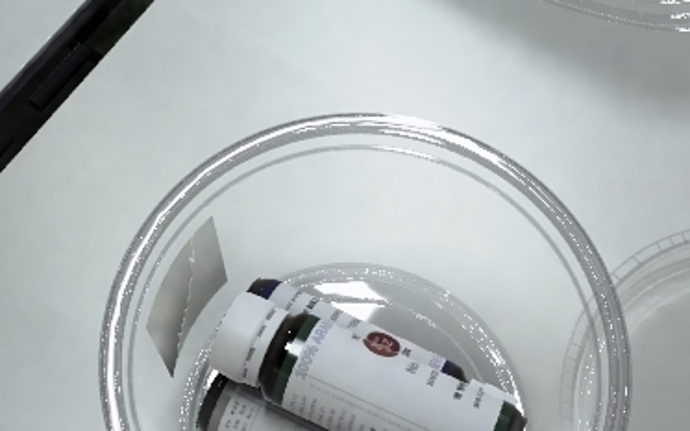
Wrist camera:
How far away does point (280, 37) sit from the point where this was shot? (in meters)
0.368 m
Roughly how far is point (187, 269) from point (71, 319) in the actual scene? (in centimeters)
6.1 cm
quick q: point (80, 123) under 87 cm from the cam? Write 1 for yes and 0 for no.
1
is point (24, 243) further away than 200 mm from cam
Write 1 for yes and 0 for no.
1
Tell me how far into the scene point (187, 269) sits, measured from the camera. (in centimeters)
28.0 cm
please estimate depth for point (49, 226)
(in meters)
0.335 m
